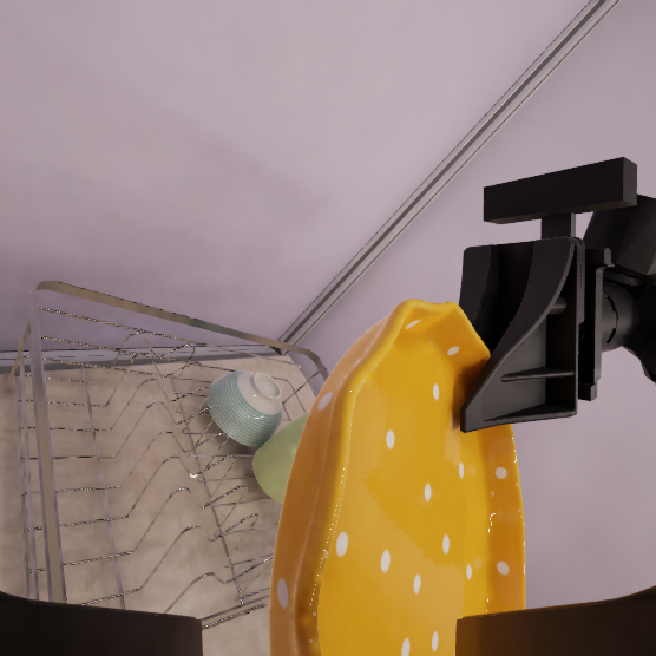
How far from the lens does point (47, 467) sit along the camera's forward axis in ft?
0.931

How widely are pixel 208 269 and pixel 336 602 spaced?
1.789 ft

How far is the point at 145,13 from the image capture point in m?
0.326

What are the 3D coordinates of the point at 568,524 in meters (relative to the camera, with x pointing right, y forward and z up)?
(0.399, 0.727, -0.325)

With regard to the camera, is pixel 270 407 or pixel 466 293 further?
pixel 270 407

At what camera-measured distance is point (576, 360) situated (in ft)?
0.794

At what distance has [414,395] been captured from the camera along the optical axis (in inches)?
7.39

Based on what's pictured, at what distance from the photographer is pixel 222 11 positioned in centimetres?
35.8

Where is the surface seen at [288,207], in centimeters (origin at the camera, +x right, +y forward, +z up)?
(-5.7, 62.2, 17.5)

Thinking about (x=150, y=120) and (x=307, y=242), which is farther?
(x=307, y=242)

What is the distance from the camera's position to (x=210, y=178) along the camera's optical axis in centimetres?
49.3

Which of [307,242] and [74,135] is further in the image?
[307,242]

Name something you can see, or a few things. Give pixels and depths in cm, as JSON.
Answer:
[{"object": "metal wire dish rack", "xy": [48, 502], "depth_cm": 27.2}]

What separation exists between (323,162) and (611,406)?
1.950 ft

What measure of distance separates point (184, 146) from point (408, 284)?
0.532 meters

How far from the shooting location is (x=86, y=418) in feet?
1.516

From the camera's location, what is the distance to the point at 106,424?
474 mm

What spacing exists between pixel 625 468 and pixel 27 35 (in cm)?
89.3
